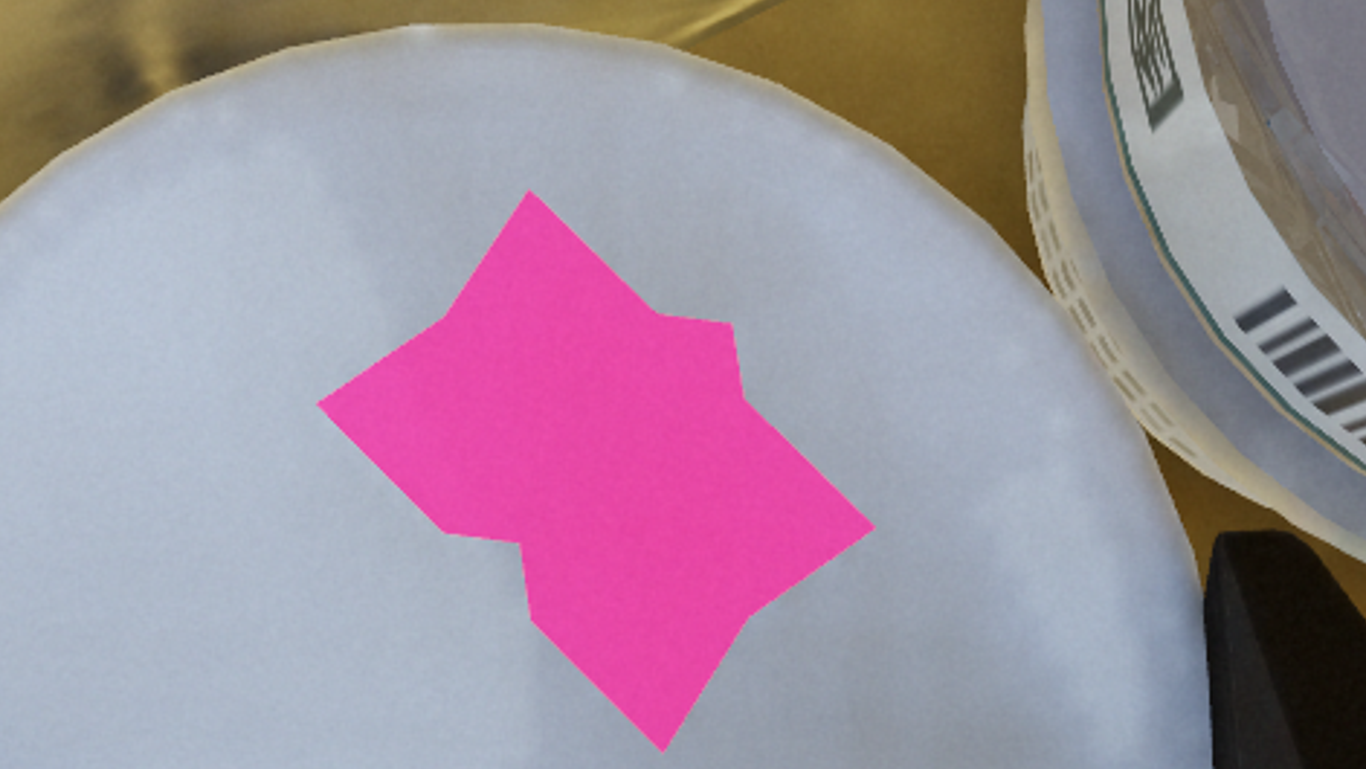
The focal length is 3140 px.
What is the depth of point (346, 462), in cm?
12.1
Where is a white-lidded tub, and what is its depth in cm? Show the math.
Location: (537, 399)
Endpoints: (457, 299), (763, 605)
Span in the image = sqrt((763 - 457)^2 + (605 - 299)^2) = 433 px
Actual span ≈ 1.7 cm
Depth = focal length * actual span / span in the image = 3140 * 1.7 / 433 = 12.3 cm
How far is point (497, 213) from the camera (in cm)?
12.4
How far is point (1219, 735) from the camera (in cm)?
11.8
